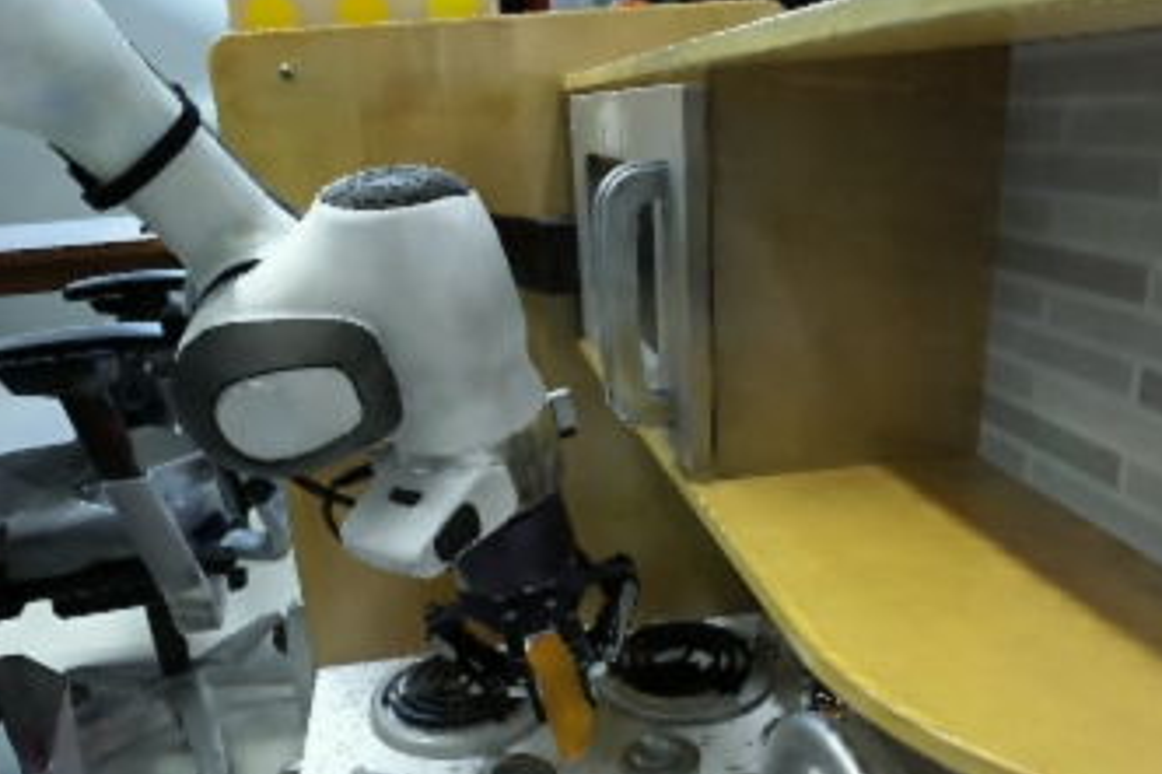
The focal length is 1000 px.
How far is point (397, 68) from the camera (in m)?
0.649
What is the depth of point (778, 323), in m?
0.416
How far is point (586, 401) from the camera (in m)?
0.744
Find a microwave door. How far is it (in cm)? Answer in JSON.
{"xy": [649, 288], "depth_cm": 51.8}
